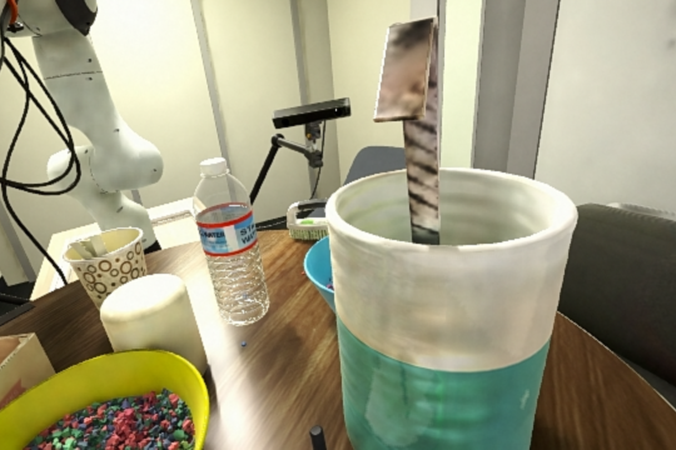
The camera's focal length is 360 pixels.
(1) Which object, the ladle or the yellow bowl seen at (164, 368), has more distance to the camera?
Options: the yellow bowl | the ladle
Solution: the yellow bowl
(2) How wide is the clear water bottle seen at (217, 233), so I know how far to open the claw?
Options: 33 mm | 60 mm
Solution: 60 mm
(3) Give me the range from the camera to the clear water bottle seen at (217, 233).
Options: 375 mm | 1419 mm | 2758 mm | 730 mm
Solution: 375 mm
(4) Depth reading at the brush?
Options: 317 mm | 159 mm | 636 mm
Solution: 636 mm
